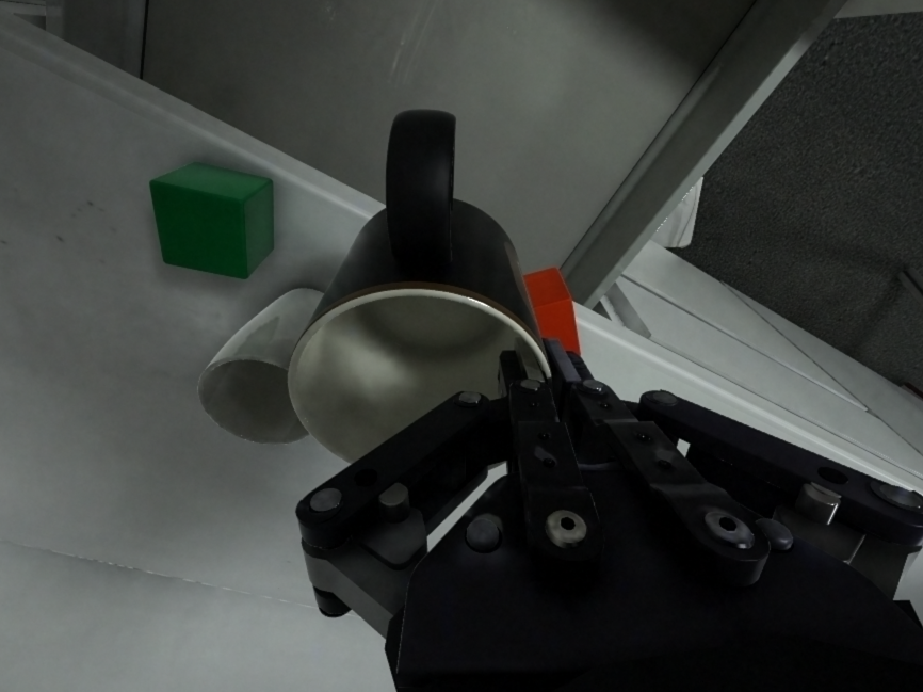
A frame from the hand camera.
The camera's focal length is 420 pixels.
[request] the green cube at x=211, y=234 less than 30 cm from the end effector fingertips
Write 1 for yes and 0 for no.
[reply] 1
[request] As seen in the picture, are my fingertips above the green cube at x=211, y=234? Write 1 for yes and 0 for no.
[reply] 0
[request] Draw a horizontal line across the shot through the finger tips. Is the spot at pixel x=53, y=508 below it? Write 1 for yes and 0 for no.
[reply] 1
